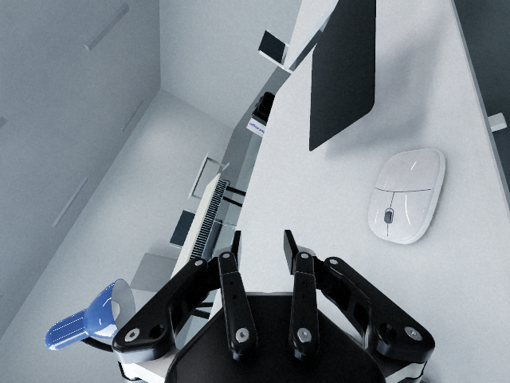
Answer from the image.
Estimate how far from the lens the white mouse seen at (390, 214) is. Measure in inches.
about 7.6 inches
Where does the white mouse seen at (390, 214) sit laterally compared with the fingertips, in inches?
5.7 inches to the right
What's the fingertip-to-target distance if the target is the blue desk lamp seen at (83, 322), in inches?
about 17.1 inches
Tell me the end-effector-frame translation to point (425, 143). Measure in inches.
7.9 inches to the right, then 3.5 inches up, then 2.6 inches forward
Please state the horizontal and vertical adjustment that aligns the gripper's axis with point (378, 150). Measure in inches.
7.1 inches to the right, then 3.1 inches up
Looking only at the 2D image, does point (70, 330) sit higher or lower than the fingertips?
lower
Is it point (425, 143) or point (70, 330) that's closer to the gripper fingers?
point (425, 143)
